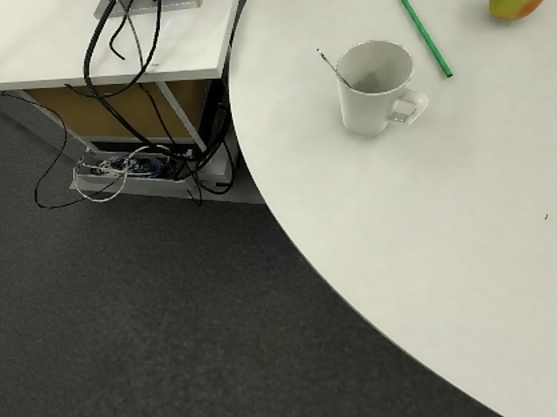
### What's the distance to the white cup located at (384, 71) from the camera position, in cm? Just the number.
42

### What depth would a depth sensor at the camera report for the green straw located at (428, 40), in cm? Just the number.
50

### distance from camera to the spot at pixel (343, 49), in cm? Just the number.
53

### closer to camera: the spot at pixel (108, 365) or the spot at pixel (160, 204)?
spot at pixel (108, 365)

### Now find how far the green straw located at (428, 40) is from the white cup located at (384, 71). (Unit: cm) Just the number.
15

